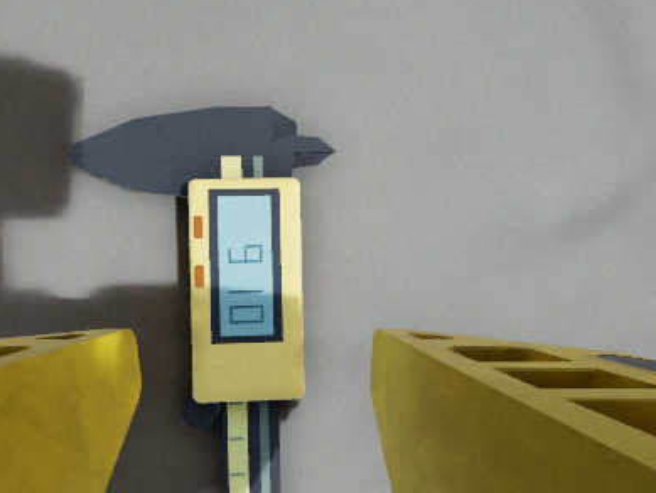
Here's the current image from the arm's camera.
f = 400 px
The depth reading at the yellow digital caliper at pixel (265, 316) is 10.6 cm.
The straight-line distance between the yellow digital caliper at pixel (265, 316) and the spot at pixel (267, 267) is 1.3 cm.
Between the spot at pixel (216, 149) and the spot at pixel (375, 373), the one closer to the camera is the spot at pixel (375, 373).
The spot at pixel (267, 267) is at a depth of 10.6 cm.
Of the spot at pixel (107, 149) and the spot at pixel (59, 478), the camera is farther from the spot at pixel (107, 149).
